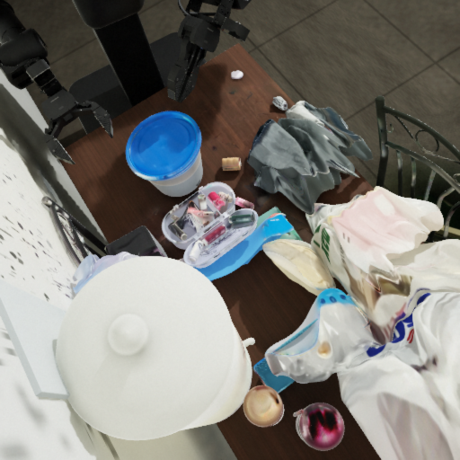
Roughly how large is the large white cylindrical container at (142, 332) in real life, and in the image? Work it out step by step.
True size ≈ 21.1 cm
Edges: (60, 370), (233, 325)
Apparent size = √((233 − 60)² + (370 − 325)²) = 179 px
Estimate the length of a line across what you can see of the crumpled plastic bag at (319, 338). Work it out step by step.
True size ≈ 21.7 cm
Edges: (270, 371), (361, 312)
Apparent size = √((361 − 270)² + (371 − 312)²) = 108 px
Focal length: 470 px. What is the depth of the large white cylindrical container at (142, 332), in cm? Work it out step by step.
Depth = focal length × true size ÷ apparent size = 470 × 21.1 ÷ 179 = 55.4 cm
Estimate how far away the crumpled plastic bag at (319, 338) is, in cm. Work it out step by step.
Depth = focal length × true size ÷ apparent size = 470 × 21.7 ÷ 108 = 94.4 cm
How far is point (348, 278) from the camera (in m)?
0.97
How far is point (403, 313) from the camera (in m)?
0.88
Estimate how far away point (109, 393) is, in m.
0.53
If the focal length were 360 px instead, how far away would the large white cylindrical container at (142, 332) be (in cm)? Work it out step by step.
Depth = focal length × true size ÷ apparent size = 360 × 21.1 ÷ 179 = 42.4 cm
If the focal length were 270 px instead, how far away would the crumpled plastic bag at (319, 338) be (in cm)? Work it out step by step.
Depth = focal length × true size ÷ apparent size = 270 × 21.7 ÷ 108 = 54.2 cm
